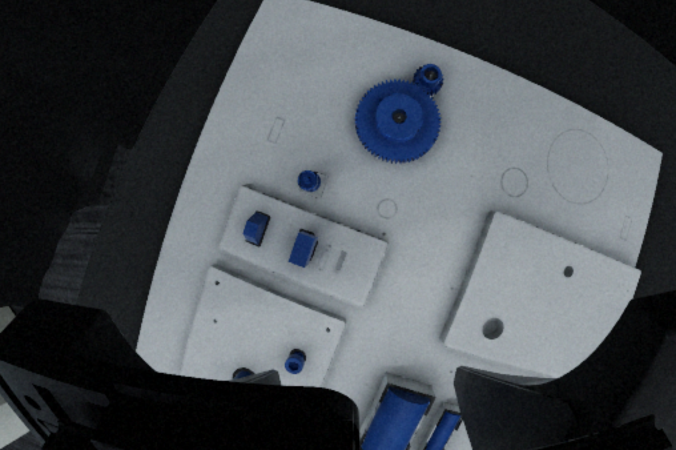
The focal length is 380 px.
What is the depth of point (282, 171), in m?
0.279
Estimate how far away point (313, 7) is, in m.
0.286
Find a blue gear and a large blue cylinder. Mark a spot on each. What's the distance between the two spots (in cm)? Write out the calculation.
Blue gear: pixel (410, 136), depth ≈ 26.0 cm
Large blue cylinder: pixel (393, 436), depth ≈ 23.6 cm
Gap across the image ≈ 21.4 cm
Depth gap = 26.0 - 23.6 = 2.4 cm
Straight-line distance = √(gap across the image² + depth gap²) = √(21.4² + 2.4²) = 21.5 cm
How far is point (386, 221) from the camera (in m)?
0.277
